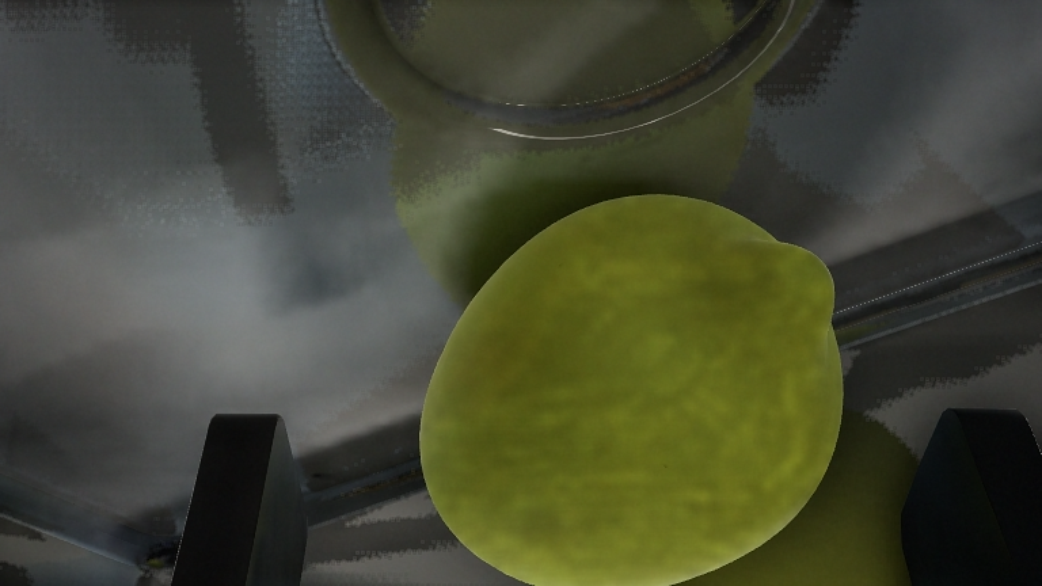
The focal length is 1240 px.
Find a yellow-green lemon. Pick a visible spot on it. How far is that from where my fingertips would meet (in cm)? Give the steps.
Where the fingertips would meet: pixel (602, 418), depth ≈ 13.8 cm
Yellow-green lemon: pixel (669, 422), depth ≈ 10.7 cm
Ahead = object depth − fingertip depth = 10.7 − 13.8 = -3.1 cm
Right of the fingertips ≈ 0.4 cm
Down from the fingertips ≈ -0.3 cm
Distance = √(ahead² + right² + down²) = √((-3.1)² + 0.4² + (-0.3)²) = 3.1 cm
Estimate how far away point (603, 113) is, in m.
0.12
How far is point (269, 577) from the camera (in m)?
0.12
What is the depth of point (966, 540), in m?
0.12
